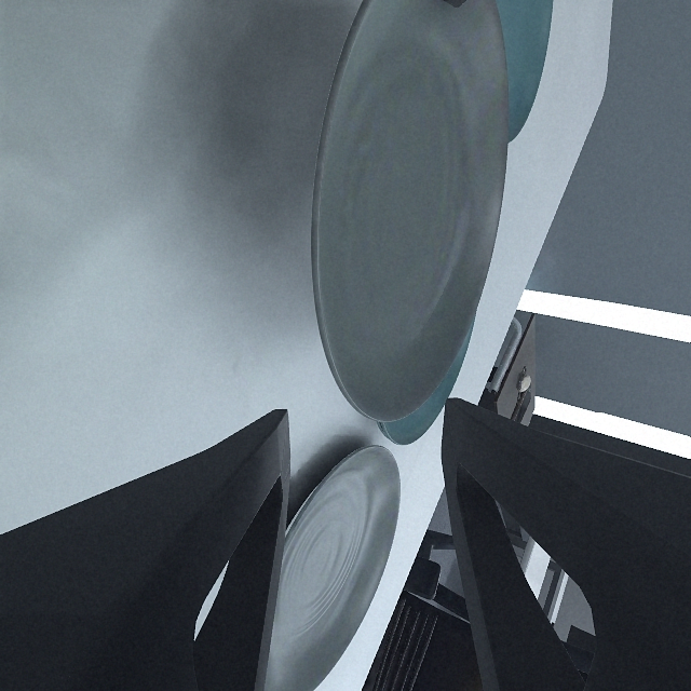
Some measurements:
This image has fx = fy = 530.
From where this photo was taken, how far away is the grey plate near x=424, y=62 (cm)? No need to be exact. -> 21 centimeters
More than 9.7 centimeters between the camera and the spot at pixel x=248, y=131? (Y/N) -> Y
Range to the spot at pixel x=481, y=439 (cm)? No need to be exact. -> 8 centimeters
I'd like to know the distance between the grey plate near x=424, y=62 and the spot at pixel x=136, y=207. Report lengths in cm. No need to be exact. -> 13 centimeters
